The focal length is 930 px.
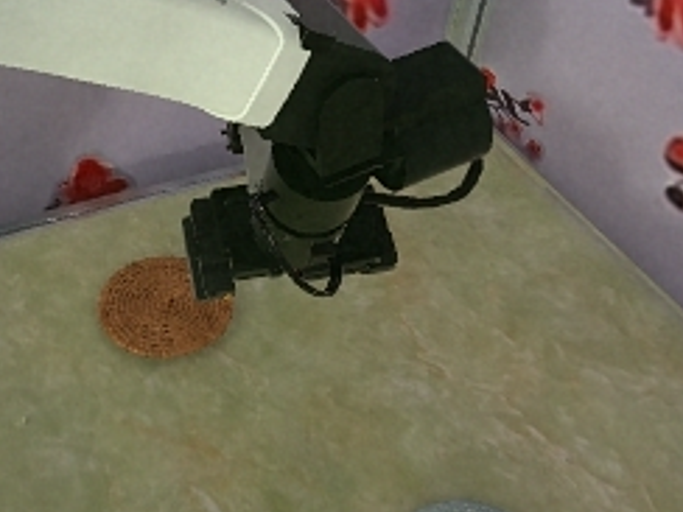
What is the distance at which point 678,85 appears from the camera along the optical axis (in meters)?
0.781

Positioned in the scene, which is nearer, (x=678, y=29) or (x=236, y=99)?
(x=236, y=99)

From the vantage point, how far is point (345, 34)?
0.435 meters

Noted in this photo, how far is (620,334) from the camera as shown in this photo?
2.585 feet

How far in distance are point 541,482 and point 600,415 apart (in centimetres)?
8.3

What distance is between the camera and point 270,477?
64.6 centimetres

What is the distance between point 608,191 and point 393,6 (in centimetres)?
27.0

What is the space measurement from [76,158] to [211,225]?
298 millimetres

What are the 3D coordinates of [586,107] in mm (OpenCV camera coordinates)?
(222, -136, 876)

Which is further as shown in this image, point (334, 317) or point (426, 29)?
point (426, 29)

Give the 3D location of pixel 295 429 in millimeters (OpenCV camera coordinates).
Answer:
(-34, 126, 677)

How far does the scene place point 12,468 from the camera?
620 mm

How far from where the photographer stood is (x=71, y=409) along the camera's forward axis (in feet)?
2.165

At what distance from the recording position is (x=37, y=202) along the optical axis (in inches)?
33.76

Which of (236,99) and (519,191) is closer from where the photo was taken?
(236,99)

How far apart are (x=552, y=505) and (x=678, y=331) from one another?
0.711 feet

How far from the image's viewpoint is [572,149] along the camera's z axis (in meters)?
0.908

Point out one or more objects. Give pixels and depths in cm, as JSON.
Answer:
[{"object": "brown coaster", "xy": [180, 325], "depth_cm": 71.9}]
